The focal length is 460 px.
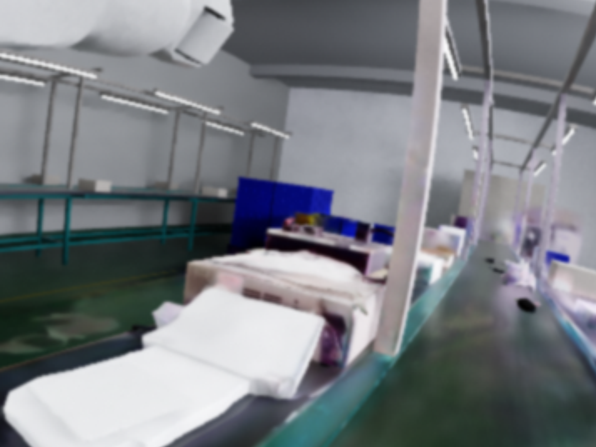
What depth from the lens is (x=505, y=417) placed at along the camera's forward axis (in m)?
0.548

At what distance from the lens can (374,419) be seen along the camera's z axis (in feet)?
1.642

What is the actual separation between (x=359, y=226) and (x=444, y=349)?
0.286m

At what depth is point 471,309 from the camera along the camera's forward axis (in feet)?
4.094

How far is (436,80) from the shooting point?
680 millimetres

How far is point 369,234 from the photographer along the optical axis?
2.905 feet

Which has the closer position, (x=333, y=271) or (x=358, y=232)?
(x=333, y=271)

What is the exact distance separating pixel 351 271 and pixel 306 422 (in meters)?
0.334

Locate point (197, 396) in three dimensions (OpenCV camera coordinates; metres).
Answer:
(-0.100, 0.174, 0.434)

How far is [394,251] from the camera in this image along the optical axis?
2.329 ft

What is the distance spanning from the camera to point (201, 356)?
52.6 centimetres

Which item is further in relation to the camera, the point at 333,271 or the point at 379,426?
the point at 333,271

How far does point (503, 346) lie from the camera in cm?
91.1

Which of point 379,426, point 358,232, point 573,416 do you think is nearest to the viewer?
point 379,426

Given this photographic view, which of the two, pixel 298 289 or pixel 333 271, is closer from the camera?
pixel 298 289

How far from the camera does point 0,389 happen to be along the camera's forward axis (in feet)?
1.263

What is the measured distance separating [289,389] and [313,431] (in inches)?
2.97

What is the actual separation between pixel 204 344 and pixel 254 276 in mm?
160

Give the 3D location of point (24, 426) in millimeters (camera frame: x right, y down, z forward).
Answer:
(-230, 167, 313)

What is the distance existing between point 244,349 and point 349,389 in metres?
0.145

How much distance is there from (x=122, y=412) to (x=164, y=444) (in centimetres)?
4.7

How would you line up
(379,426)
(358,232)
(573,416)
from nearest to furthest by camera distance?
(379,426) → (573,416) → (358,232)

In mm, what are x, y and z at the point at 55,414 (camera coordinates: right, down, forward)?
(-204, 159, 327)
